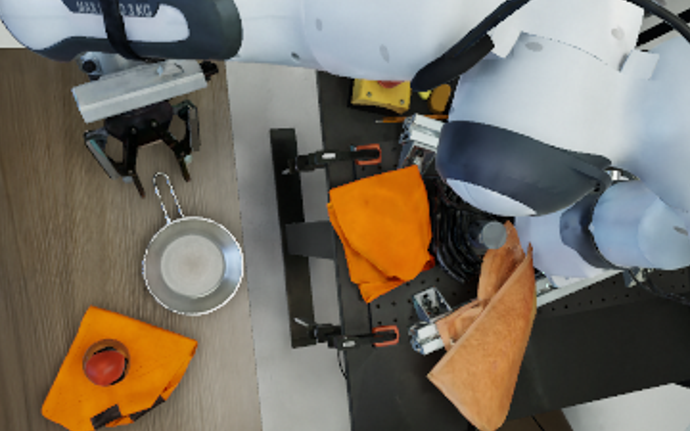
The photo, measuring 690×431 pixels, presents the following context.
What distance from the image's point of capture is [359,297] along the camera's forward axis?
81.0cm

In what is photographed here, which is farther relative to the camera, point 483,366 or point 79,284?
point 483,366

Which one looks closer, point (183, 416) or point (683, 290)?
point (183, 416)

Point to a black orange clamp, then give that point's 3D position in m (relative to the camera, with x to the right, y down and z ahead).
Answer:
[301,165], at (-0.066, -0.075, 0.843)

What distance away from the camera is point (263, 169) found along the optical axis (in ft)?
5.006

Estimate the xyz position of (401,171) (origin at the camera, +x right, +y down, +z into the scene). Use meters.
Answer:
(0.080, -0.062, 0.794)

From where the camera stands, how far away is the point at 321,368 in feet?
5.050

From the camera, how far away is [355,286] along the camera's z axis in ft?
2.655

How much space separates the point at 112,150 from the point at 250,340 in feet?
1.087

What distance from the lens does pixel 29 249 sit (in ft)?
2.354

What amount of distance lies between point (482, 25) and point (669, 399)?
206.7 cm

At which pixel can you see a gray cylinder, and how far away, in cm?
[482,238], 78.5 cm

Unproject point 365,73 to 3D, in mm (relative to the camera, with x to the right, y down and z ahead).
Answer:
(14, -98, 386)

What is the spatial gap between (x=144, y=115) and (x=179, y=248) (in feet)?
0.638

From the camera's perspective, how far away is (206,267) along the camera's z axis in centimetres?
78.6

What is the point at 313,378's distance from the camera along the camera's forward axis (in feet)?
5.022

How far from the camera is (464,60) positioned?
33.3 cm

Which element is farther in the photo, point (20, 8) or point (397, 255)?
point (397, 255)

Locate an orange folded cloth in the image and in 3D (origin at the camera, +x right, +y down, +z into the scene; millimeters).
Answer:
[165, 357], at (-251, 199, 754)

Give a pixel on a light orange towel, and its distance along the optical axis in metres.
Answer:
(462, 372), 0.786 metres

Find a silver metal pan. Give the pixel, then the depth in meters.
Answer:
(196, 265), 0.782 meters

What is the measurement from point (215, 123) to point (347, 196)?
21.8 centimetres
